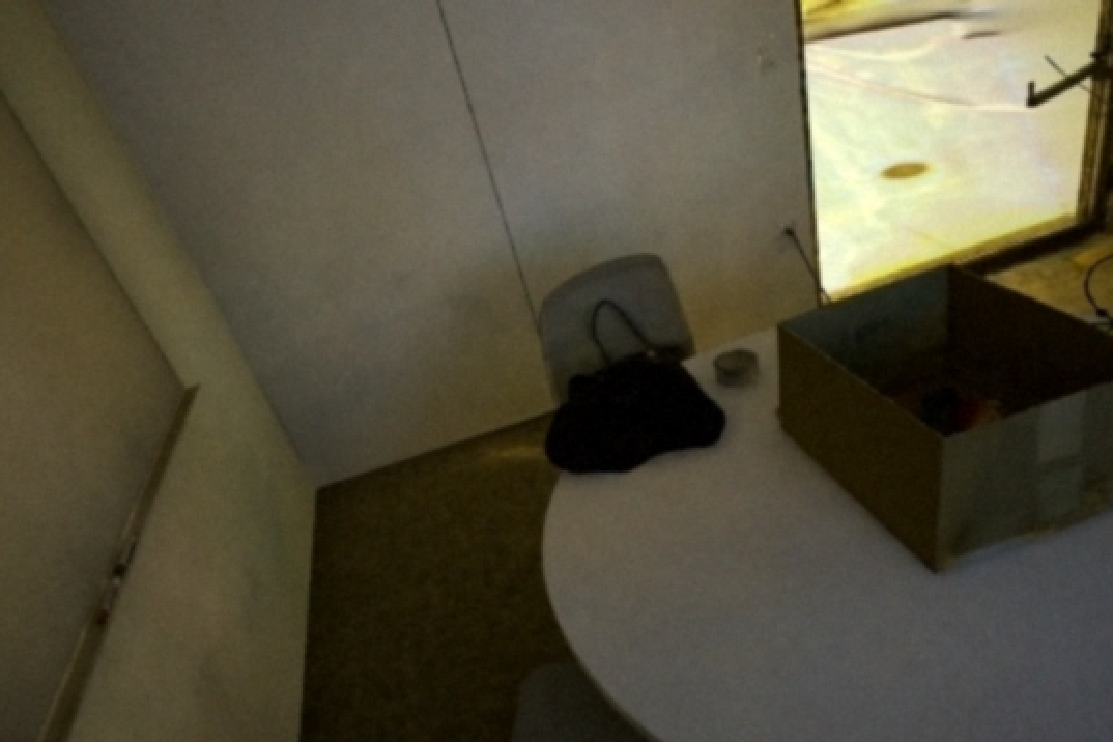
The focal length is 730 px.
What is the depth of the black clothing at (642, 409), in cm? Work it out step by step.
Physical size ≈ 39.5 cm
Endpoints: (545, 440), (702, 390)
Size in the image = √((702 - 545)² + (440 - 390)²) = 165 px
Depth = focal length × physical size / size in the image = 730 × 39.5 / 165 = 174.8 cm
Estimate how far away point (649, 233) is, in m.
2.93
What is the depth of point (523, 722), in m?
1.52
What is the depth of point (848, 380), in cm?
127.4
